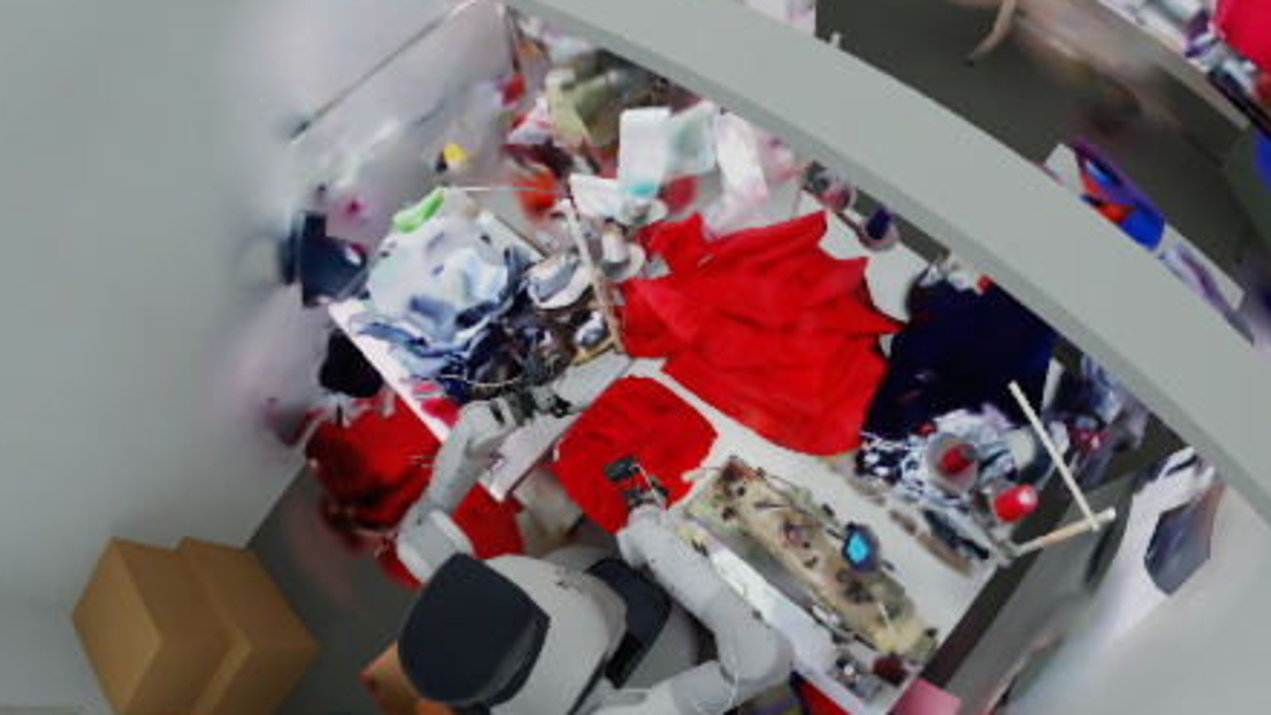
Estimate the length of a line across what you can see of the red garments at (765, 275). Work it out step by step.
Actual size: about 56.5 cm
Edges: (620, 283), (864, 271)
Size in the image = sqrt((864 - 620)^2 + (283 - 271)^2) = 244 px
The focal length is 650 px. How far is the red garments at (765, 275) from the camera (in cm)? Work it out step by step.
Depth = focal length * actual size / size in the image = 650 * 56.5 / 244 = 150.5 cm
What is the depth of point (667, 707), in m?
1.02
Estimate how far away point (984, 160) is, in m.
0.41
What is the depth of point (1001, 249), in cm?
39.5
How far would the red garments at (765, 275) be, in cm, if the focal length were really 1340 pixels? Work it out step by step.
Depth = focal length * actual size / size in the image = 1340 * 56.5 / 244 = 310.3 cm
